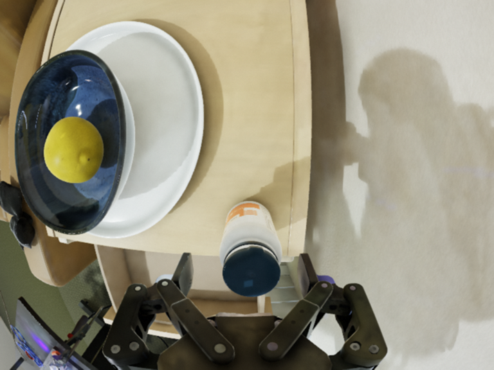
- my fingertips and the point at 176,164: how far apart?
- Approximately 12 cm.
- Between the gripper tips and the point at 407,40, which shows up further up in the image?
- In the image, the point at 407,40 appears further up.
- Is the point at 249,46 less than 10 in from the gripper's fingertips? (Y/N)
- Y
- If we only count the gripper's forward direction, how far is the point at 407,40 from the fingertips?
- Around 3 cm forward.
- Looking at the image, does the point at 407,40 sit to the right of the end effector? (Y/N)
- Y
